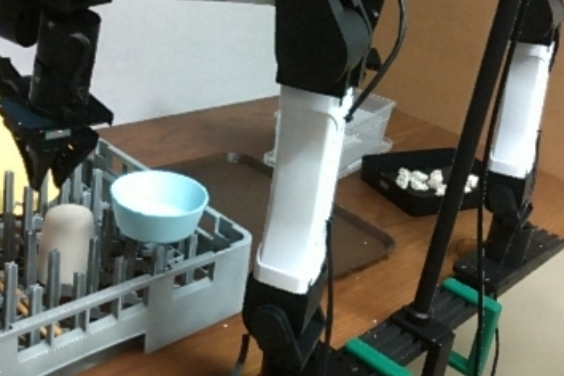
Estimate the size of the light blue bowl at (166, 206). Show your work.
Actual span ≈ 10.7 cm
Edges: (113, 207), (203, 207)
Apparent span = 203 − 113 = 90 px
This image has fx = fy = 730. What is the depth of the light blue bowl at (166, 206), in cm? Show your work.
Distance from the camera = focal length × actual span ÷ apparent span = 730 × 10.7 ÷ 90 = 86.8 cm
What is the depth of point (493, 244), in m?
1.095
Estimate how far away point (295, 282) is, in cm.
67.4
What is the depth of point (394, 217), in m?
1.275
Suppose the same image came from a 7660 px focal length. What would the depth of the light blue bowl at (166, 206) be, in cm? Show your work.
Distance from the camera = focal length × actual span ÷ apparent span = 7660 × 10.7 ÷ 90 = 910.7 cm
